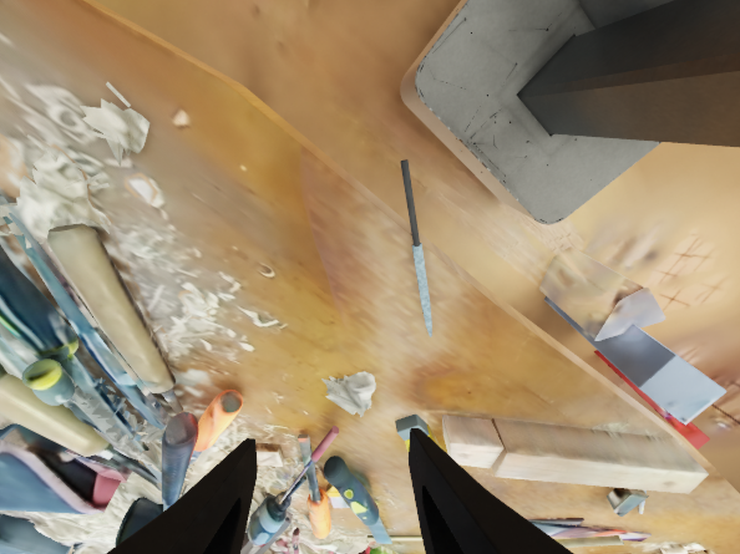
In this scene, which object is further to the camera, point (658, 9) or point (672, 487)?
point (658, 9)

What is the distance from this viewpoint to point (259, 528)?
0.33m

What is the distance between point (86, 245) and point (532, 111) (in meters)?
0.74

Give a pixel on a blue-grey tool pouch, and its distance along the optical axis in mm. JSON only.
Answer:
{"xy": [74, 482], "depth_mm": 254}

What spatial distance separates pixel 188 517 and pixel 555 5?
0.79 metres

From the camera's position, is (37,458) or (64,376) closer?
(64,376)

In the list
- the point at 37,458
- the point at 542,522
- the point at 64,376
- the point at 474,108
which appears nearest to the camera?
the point at 64,376

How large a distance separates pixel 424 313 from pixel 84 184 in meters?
0.25

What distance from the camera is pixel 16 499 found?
0.857 feet

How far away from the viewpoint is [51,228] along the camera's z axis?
0.15 metres

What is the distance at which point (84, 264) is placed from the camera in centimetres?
15.4

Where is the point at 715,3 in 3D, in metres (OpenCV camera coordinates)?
(0.355, -0.294, 0.331)

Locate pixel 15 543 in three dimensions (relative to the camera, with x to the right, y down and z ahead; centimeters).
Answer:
(-53.3, 39.2, 35.8)

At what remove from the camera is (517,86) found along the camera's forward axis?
0.58m

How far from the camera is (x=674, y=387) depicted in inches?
32.67

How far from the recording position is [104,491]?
273 mm

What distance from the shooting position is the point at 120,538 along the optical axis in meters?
0.30

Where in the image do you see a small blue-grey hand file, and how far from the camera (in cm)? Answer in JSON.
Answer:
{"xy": [421, 283], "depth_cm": 20.7}

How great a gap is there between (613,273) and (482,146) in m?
0.58
